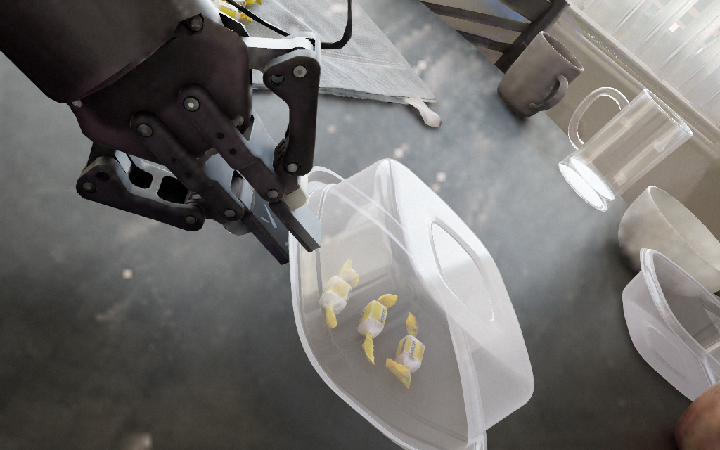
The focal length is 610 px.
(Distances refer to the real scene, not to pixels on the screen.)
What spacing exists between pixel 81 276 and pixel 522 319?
357 mm

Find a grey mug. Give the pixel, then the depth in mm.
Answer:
[547,60], 891 mm

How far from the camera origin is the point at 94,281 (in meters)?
0.28

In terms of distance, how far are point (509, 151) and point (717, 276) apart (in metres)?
0.29

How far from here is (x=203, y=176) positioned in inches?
10.68

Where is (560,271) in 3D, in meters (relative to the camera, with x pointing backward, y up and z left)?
(-0.635, -0.048, -0.208)

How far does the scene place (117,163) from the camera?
27.6 centimetres

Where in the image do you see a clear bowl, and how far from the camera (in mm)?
(376, 275), 286 mm

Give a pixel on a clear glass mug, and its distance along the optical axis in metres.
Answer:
(612, 152), 0.831 metres

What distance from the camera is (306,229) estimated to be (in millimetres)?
305

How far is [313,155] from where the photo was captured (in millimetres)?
271

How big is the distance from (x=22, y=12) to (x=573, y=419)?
43.1 cm

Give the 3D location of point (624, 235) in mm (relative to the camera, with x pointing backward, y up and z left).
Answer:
(-776, -13, -336)

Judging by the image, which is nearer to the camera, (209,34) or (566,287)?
(209,34)

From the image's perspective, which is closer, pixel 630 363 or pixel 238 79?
pixel 238 79

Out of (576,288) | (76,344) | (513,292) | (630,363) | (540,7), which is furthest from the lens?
(540,7)

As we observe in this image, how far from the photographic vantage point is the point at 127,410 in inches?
9.88

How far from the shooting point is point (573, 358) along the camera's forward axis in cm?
52.2

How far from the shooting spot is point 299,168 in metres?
0.28

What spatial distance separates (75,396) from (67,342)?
0.03m
